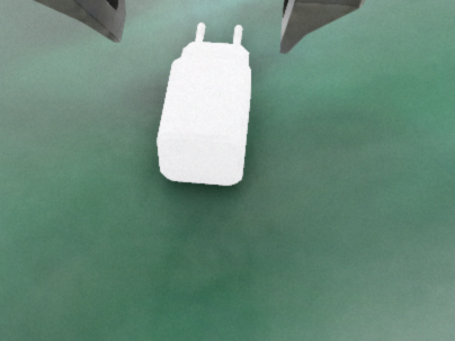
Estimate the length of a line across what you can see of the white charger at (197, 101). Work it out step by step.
Real span: about 3.8 cm
Edges: (165, 98), (249, 107)
Span in pixels = sqrt((249 - 165)^2 + (107 - 98)^2) = 84 px
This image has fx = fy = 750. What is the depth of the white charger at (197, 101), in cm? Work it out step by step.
Depth = focal length * real span / span in pixels = 750 * 3.8 / 84 = 33.9 cm
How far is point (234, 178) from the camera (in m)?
0.334
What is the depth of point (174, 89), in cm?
33.5
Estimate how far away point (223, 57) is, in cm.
36.1
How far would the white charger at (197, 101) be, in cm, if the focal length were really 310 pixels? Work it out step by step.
Depth = focal length * real span / span in pixels = 310 * 3.8 / 84 = 14.0 cm
